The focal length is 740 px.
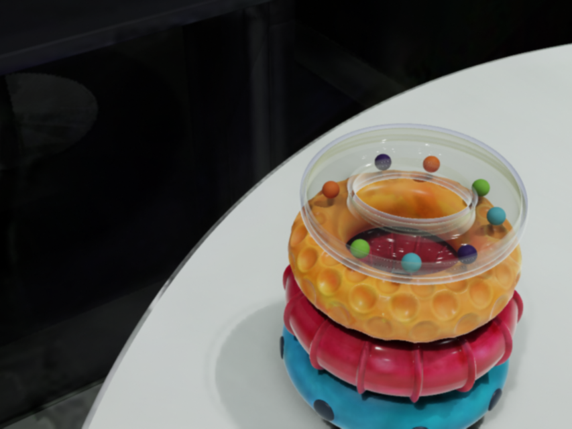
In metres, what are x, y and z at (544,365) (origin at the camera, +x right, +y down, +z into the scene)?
(0.114, 0.067, 0.330)

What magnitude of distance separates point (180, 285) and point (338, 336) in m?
0.123

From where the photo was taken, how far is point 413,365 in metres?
0.265

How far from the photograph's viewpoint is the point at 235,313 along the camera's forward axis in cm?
35.6

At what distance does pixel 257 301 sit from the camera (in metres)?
0.362

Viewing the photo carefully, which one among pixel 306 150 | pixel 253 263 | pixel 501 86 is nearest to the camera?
pixel 253 263

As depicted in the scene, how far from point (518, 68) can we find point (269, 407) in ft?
1.170

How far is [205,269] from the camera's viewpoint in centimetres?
38.1

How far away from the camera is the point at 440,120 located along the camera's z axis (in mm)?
495

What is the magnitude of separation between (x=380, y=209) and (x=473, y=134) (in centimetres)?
20.3

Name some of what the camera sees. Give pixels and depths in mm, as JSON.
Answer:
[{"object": "clear ring", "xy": [419, 152], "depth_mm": 289}]

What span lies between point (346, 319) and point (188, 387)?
0.095 meters

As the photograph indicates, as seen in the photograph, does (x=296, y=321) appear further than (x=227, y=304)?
No

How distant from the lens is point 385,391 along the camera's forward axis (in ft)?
0.891

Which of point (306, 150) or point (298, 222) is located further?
point (306, 150)

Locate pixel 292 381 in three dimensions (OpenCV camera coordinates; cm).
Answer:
(0.3, 6.9, 30.6)

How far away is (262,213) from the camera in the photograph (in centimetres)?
41.8

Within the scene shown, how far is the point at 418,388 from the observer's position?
0.265 metres
